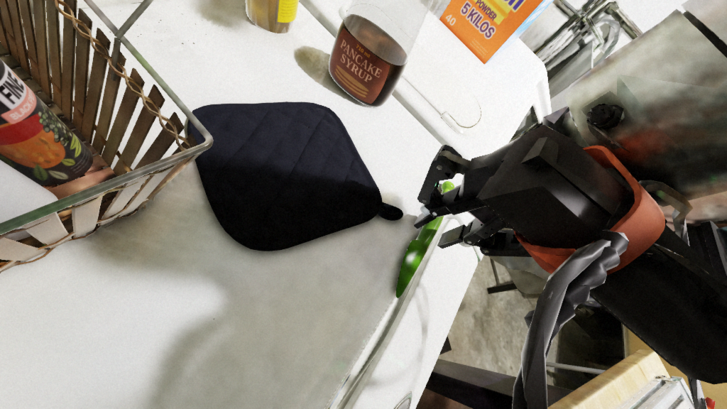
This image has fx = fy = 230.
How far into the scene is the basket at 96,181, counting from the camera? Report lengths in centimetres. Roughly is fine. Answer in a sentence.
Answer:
The basket at 96,181 sits about 18 centimeters away.
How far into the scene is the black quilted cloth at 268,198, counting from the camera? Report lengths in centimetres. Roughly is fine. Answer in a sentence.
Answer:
The black quilted cloth at 268,198 sits about 23 centimeters away.
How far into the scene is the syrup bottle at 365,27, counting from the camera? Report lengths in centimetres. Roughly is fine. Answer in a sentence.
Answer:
The syrup bottle at 365,27 sits about 26 centimeters away.
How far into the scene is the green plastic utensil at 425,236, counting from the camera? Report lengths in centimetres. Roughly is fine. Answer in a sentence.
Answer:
The green plastic utensil at 425,236 sits about 28 centimeters away.
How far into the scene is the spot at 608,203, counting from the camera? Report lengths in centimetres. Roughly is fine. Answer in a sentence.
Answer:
The spot at 608,203 sits about 9 centimeters away.
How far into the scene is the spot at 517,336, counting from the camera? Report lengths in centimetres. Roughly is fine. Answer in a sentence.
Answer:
The spot at 517,336 sits about 142 centimeters away.
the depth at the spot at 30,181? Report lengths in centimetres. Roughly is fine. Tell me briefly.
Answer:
Close to 14 centimeters.
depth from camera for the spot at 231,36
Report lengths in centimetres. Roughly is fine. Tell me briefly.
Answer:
About 29 centimeters from the camera.
